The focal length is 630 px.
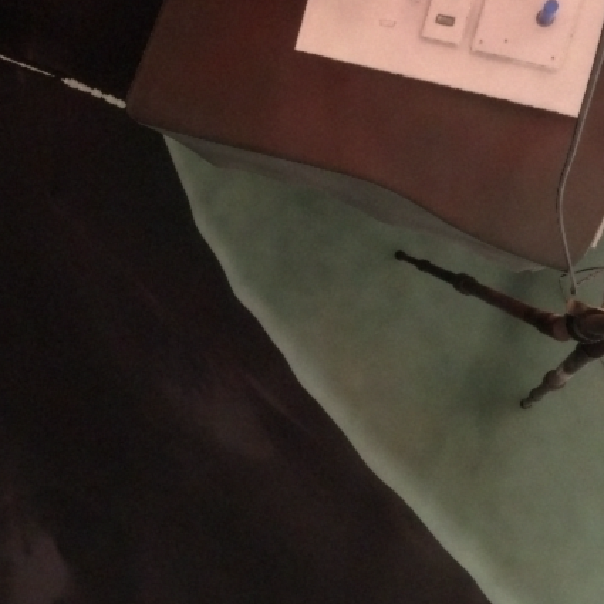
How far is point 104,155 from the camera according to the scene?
4.355 ft

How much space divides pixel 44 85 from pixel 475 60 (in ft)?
2.790

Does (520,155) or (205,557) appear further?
(205,557)

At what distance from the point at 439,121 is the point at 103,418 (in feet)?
2.002

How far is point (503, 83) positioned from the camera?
78.6cm

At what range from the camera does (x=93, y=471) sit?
790 millimetres

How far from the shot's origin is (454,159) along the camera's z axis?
2.684ft

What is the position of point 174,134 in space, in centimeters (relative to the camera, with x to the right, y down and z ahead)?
(-18.8, -24.7, 91.5)

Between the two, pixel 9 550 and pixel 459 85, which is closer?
pixel 9 550

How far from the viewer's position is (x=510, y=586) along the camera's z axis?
1.602 meters

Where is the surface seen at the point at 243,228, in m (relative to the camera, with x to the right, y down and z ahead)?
(-0.154, -0.197, 1.657)

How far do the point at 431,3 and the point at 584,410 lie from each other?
110.4 centimetres

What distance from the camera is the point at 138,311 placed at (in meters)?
1.166

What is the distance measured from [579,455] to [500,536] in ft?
0.935

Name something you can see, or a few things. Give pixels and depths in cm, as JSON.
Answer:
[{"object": "light stand", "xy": [587, 327], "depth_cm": 60.1}]

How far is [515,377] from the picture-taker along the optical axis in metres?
1.546

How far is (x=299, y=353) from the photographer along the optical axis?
1.659 m
